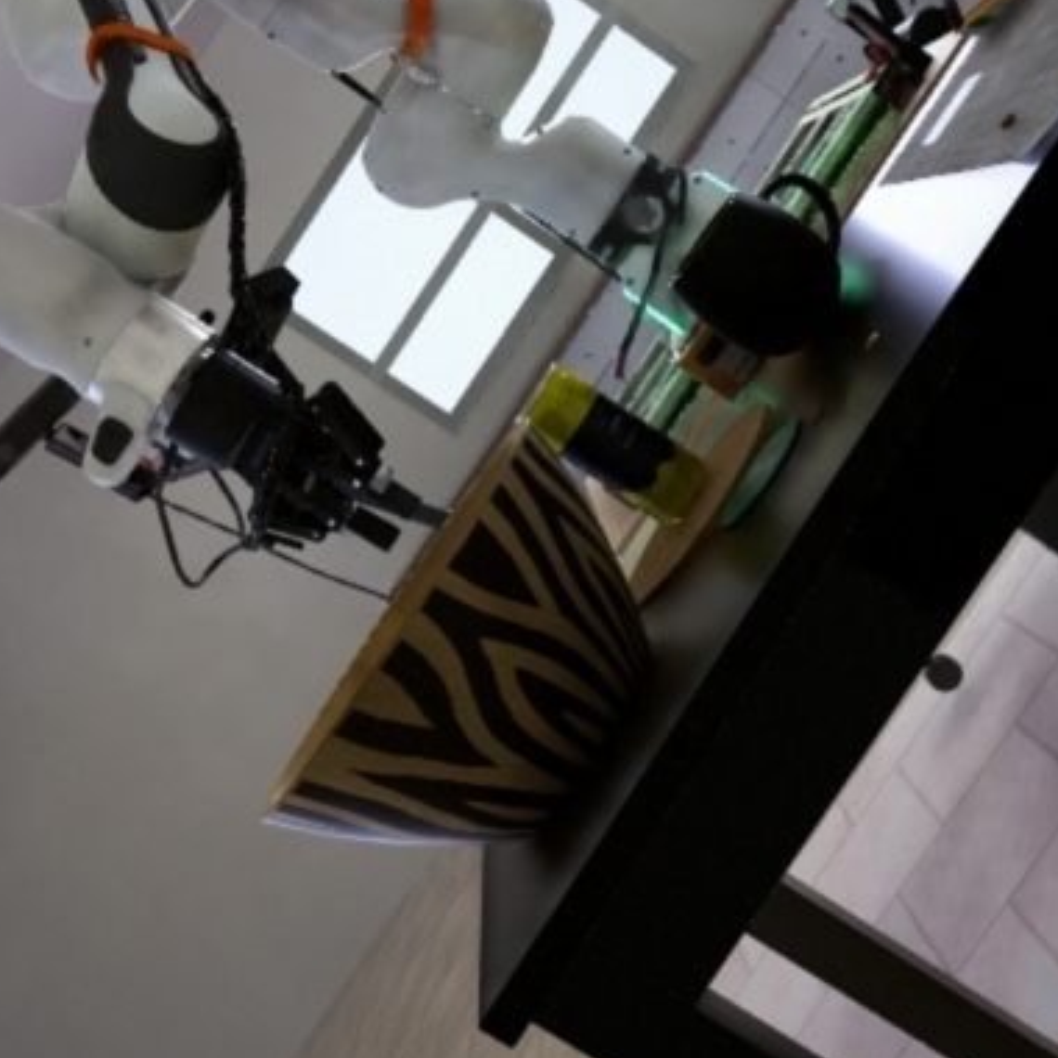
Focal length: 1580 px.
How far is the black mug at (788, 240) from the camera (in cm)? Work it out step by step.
True span ~ 14.0 cm
Edges: (721, 336), (826, 189)
Apparent span = sqrt((826 - 721)**2 + (336 - 189)**2) = 181 px
Depth = focal length * true span / apparent span = 1580 * 14.0 / 181 = 122.2 cm
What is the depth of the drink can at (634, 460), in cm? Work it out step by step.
True span ~ 14.4 cm
Edges: (531, 391), (695, 501)
Apparent span = sqrt((695 - 531)**2 + (501 - 391)**2) = 197 px
Depth = focal length * true span / apparent span = 1580 * 14.4 / 197 = 115.5 cm
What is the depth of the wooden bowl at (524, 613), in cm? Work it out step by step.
True span ~ 23.8 cm
Edges: (386, 843), (599, 523)
Apparent span = sqrt((599 - 386)**2 + (843 - 523)**2) = 384 px
Depth = focal length * true span / apparent span = 1580 * 23.8 / 384 = 97.9 cm
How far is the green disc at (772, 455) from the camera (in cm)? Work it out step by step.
True span ~ 8.8 cm
Edges: (725, 528), (798, 417)
Apparent span = sqrt((798 - 725)**2 + (528 - 417)**2) = 133 px
Depth = focal length * true span / apparent span = 1580 * 8.8 / 133 = 104.5 cm
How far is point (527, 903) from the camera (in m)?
0.924
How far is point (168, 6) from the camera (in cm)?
138.5
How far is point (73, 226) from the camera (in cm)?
109.7
